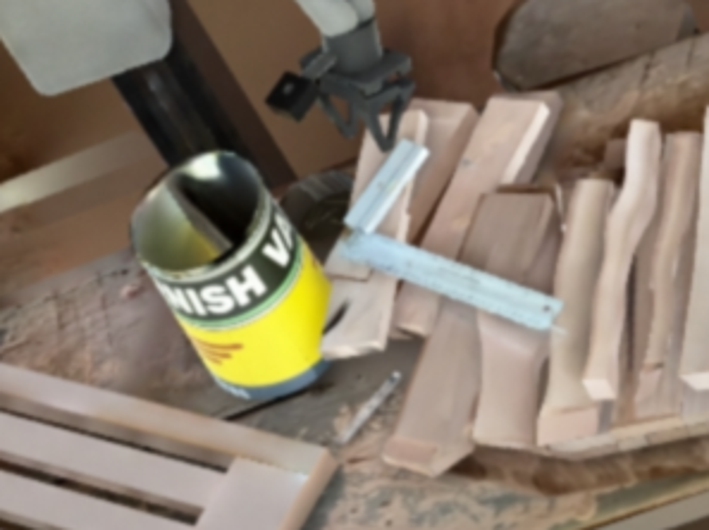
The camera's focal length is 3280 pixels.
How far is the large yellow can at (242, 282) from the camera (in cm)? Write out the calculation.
Physical span ≈ 26.6 cm
Edge pixels: (168, 167), (307, 383)
Span in the image = √((307 - 168)² + (383 - 167)²) = 257 px
Depth = focal length × physical span / span in the image = 3280 × 26.6 / 257 = 339.5 cm
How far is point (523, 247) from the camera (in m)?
3.304
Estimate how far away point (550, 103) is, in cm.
349.1
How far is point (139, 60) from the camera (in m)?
3.662
